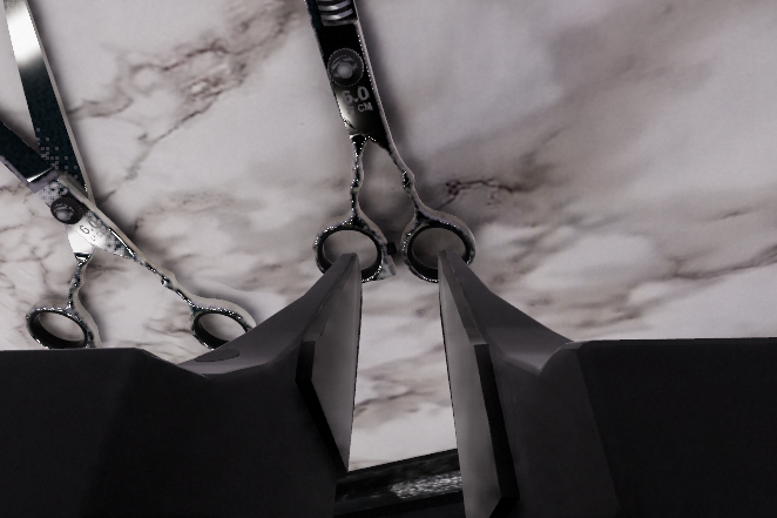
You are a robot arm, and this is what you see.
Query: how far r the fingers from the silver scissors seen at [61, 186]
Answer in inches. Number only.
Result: 4.2
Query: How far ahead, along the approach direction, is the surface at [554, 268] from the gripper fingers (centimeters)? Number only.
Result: 1.2
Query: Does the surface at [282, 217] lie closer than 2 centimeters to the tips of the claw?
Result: No
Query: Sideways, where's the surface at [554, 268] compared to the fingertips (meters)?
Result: 0.055 to the right
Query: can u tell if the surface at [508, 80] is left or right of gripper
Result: right
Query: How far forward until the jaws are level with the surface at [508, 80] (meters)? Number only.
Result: 0.034
